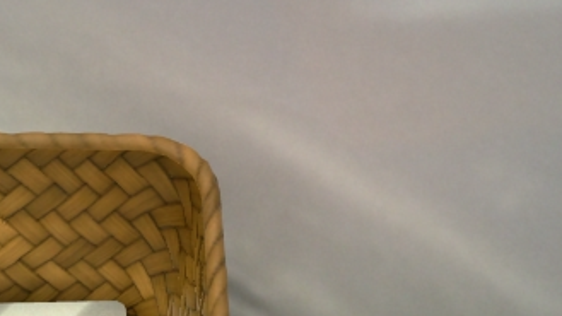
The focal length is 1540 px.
[request] Based on this photo, what's the distance between the surface at (64, 198) and the surface at (212, 183)? No need to be exact.
[reply] Around 4 cm.
[request] Based on this photo, what's the distance between the surface at (72, 270) and the surface at (147, 291)? No need to be exact.
[reply] Around 2 cm.
[request] Based on this photo, what's the distance between the surface at (98, 219) and the surface at (23, 195)? No need to be exact.
[reply] Around 2 cm.
[request] Camera distance of the surface at (135, 200)? No need to be exact.
[reply] It's roughly 42 cm from the lens.
[request] What's the range from the camera to the surface at (212, 183)? No need to be exact.
[reply] I'd say 40 cm.
